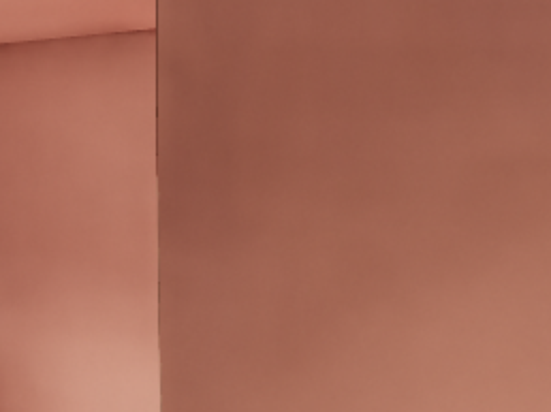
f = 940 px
> Can you tell how far the surface at (1, 331) is from the camera? [meters] Reply in plain English.
It's 0.174m away.
> Can you tell how far the surface at (451, 148) is from the camera? [meters] Reply in plain English.
It's 0.063m away.
> Can you tell how far the surface at (99, 60) is from the camera? [meters] Reply in plain English.
It's 0.153m away.
> Can you tell how far the surface at (146, 18) is from the camera? [meters] Reply in plain English.
It's 0.138m away.
> Can you tell how far the surface at (434, 244) is from the camera? [meters] Reply in plain English.
It's 0.064m away.
> Can you tell how far the surface at (13, 368) is from the camera? [meters] Reply in plain English.
It's 0.173m away.
